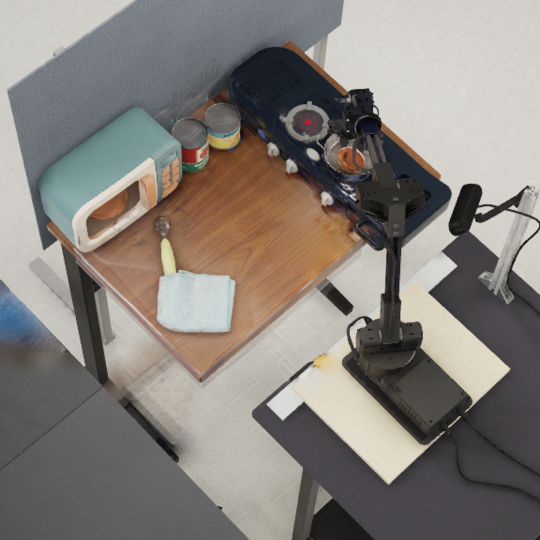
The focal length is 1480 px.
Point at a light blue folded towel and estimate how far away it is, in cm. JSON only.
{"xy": [181, 292], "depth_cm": 253.4}
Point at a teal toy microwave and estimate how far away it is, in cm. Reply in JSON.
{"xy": [99, 175], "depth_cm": 247.7}
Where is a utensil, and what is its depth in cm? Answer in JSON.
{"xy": [165, 226], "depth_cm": 260.0}
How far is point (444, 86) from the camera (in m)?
3.626
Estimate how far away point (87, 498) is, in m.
2.329
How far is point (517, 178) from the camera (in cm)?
352.4
